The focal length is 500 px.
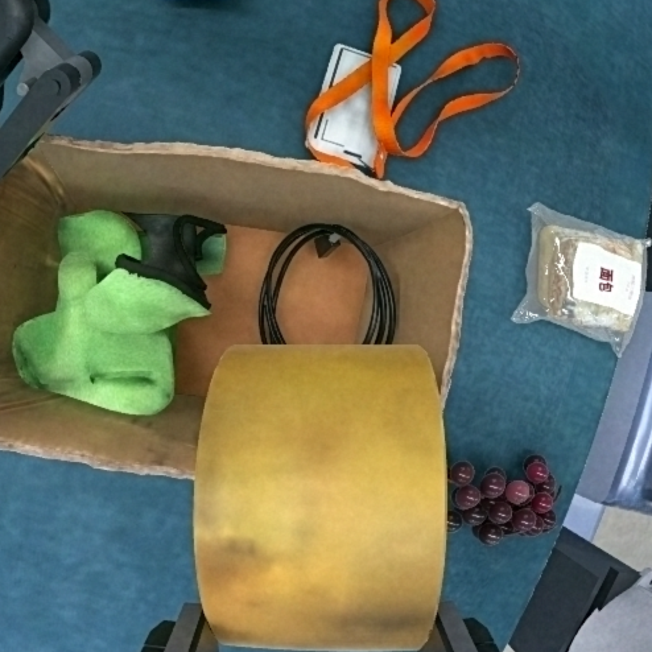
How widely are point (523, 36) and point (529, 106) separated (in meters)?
0.077

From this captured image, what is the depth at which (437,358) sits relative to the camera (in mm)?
227

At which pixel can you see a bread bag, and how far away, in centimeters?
[586,275], 35.2 centimeters

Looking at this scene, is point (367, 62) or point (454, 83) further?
point (454, 83)

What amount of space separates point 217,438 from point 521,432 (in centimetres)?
36.7

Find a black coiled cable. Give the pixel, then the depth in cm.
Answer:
(327,236), 31.1 cm

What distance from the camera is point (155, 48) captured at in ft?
1.092

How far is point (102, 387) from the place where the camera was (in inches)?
10.11

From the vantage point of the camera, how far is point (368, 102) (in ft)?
1.199

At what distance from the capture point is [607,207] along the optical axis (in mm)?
421

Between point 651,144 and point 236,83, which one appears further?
point 651,144

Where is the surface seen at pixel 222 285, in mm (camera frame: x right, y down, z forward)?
(-72, -28, 343)

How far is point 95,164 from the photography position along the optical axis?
21.4cm

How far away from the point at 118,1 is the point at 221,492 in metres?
0.404

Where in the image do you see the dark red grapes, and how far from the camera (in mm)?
(521, 507), 368 mm

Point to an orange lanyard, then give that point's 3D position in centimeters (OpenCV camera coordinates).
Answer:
(375,69), at (4.0, -20.1, 35.7)

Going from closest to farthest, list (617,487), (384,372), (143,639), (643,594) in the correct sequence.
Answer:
1. (384,372)
2. (143,639)
3. (643,594)
4. (617,487)

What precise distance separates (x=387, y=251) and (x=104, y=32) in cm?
28.2

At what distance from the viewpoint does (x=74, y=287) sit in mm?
253

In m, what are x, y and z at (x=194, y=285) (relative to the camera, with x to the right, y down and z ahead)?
(-0.069, -0.022, 0.258)

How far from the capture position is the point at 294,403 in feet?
0.347
